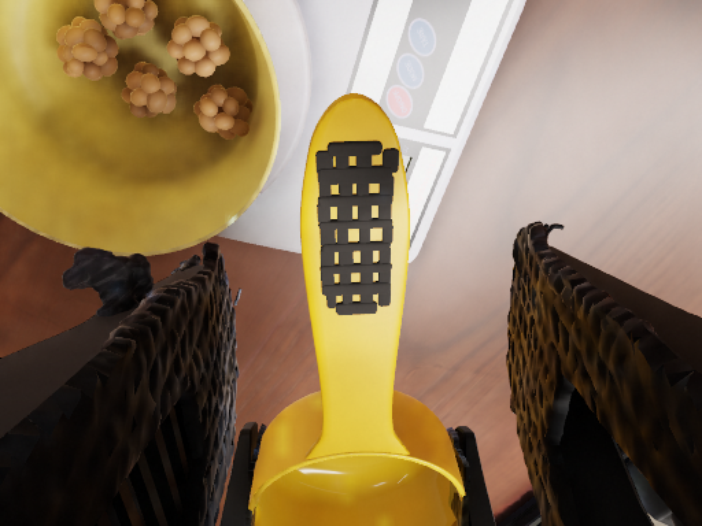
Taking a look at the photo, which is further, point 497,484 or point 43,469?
point 497,484

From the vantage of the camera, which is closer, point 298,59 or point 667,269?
point 298,59

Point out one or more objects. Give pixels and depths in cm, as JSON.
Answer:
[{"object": "yellow measuring scoop", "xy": [318, 440], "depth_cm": 15.2}]

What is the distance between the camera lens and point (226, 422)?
0.083m

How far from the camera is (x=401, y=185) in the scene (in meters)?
0.112

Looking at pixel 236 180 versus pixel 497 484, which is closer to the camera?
pixel 236 180

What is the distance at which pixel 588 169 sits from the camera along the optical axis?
11.87 inches

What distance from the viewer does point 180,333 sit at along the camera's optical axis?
0.064 metres

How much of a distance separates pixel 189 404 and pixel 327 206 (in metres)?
0.055

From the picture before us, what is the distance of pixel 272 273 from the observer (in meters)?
0.337

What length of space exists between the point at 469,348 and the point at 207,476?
1.031 ft

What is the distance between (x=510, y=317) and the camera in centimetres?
9.4

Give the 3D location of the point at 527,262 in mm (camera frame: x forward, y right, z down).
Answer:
(82, 24, 0)

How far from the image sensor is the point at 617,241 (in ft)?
1.072

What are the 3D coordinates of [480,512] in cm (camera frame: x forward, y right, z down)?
(16.9, 3.7, 7.1)

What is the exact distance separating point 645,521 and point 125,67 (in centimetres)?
22.7

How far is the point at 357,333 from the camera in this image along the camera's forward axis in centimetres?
13.1

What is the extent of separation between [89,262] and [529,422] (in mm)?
59
